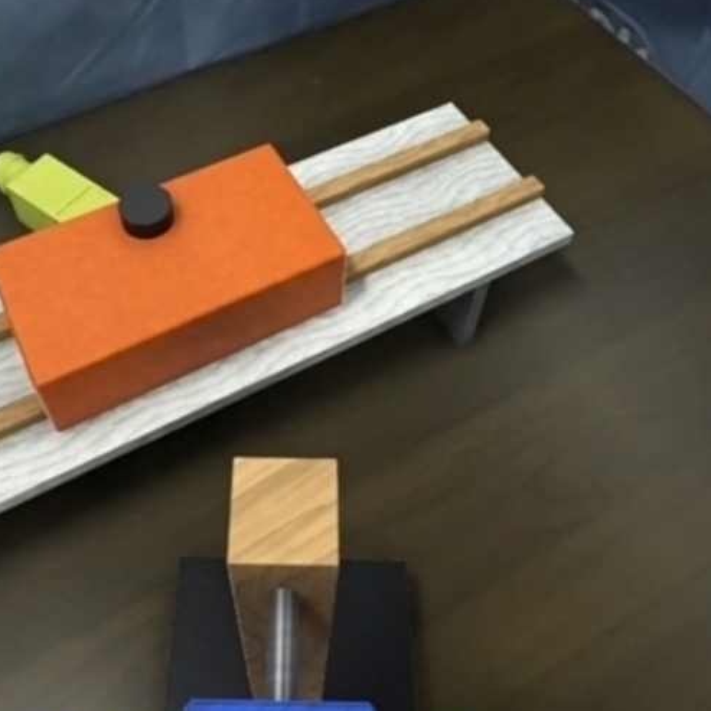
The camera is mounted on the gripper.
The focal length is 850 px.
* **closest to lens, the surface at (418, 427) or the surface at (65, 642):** the surface at (65, 642)
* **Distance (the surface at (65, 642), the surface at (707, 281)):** 36 centimeters
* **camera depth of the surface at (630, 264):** 47 centimeters
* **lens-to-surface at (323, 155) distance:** 42 centimeters
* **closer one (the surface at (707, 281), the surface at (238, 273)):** the surface at (238, 273)
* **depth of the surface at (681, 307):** 46 centimeters
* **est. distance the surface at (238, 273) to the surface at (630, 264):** 24 centimeters
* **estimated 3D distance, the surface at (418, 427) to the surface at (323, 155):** 14 centimeters
